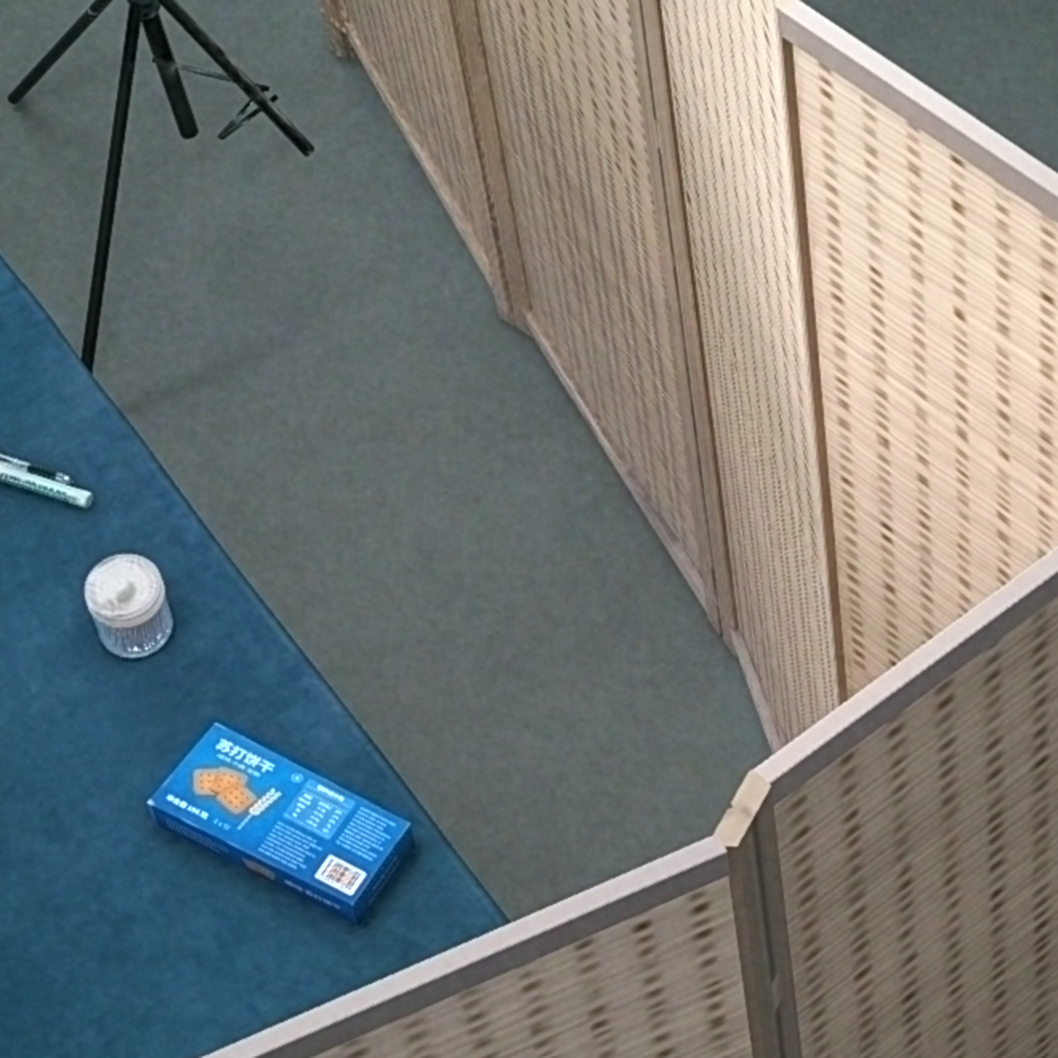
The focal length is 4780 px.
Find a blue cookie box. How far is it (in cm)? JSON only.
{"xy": [197, 803], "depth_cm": 428.7}
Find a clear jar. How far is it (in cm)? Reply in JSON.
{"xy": [124, 642], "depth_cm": 439.4}
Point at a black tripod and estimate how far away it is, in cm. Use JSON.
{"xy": [148, 10], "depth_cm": 529.3}
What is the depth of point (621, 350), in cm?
507.9
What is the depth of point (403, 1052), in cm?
312.7
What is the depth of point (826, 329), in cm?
379.0
